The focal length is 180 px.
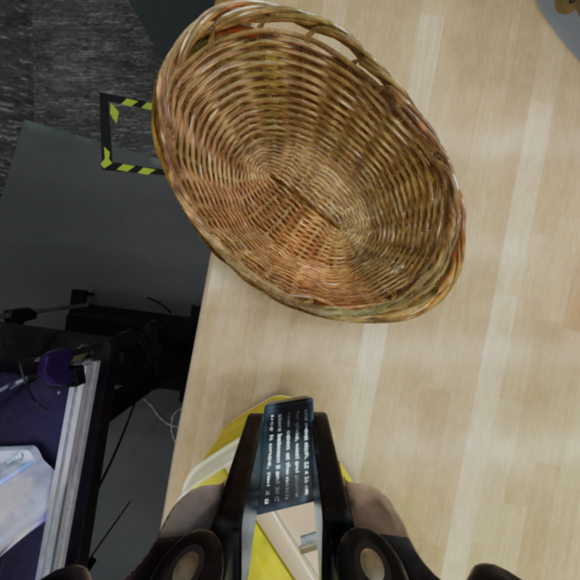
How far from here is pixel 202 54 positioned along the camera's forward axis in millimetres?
119

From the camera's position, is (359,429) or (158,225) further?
(158,225)

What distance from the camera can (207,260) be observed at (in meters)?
1.172

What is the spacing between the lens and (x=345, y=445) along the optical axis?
0.190m

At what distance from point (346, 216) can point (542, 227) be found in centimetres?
21.8

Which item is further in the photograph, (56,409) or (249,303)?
(56,409)

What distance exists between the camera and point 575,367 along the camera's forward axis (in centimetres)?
18.3

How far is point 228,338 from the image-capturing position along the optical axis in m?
0.192

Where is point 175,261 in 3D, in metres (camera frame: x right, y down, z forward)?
(-0.759, -0.194, 1.179)

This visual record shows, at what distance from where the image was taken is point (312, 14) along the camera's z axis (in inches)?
4.20

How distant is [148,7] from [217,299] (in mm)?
1466

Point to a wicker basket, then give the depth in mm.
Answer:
(218, 18), 110 mm

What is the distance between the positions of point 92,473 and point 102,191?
1552mm

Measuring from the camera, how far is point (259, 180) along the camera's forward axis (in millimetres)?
164

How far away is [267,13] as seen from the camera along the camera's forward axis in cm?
10.9

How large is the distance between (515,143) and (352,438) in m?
0.360

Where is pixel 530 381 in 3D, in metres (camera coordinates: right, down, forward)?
(0.259, 0.098, 0.184)

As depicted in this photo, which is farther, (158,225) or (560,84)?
(158,225)
